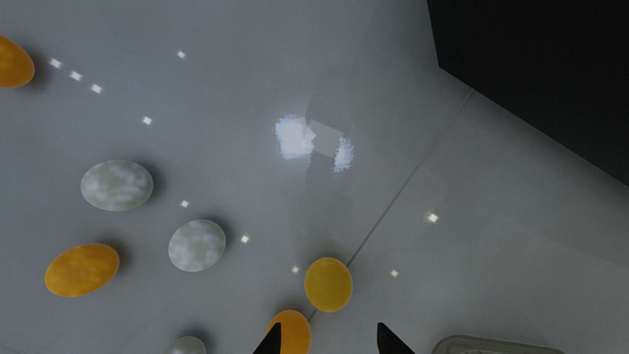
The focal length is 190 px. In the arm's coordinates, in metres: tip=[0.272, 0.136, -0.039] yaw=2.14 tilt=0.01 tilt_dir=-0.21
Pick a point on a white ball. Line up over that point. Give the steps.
White ball: at (128, 183)
Spot straight below the gripper: (326, 298)
Offset right in the image ≈ -0.148 m
Offset up in the image ≈ 0.085 m
Image right, in the arm's axes = (cos(yaw), sin(yaw)) = (cos(2.14), sin(2.14)) = (-0.539, 0.842)
Image up, in the arm's axes = (-sin(yaw), cos(yaw)) = (-0.842, -0.539)
Move = offset right × image right + offset up × image up = -0.148 × (-0.539, 0.842) + 0.085 × (-0.842, -0.539) = (0.008, -0.170) m
Goal = tip + move = (0.272, 0.136) + (0.008, -0.170) = (0.280, -0.034) m
Distance to move = √(0.008² + (-0.170)²) = 0.170 m
Already lined up (within 0.02 m)? 0.170 ≥ 0.02, so no
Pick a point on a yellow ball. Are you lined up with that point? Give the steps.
Yellow ball: at (325, 297)
Spot straight below the gripper: (326, 298)
Offset right in the image ≈ -0.001 m
Offset up in the image ≈ 0.001 m
Image right, in the arm's axes = (cos(yaw), sin(yaw)) = (cos(2.14), sin(2.14)) = (-0.539, 0.842)
Image up, in the arm's axes = (-sin(yaw), cos(yaw)) = (-0.842, -0.539)
Move = offset right × image right + offset up × image up = -0.001 × (-0.539, 0.842) + 0.001 × (-0.842, -0.539) = (0.000, -0.001) m
Goal = tip + move = (0.272, 0.136) + (0.000, -0.001) = (0.272, 0.135) m
Distance to move = √(0.000² + (-0.001)²) = 0.001 m
Lined up (within 0.02 m)? 0.001 < 0.02, so yes
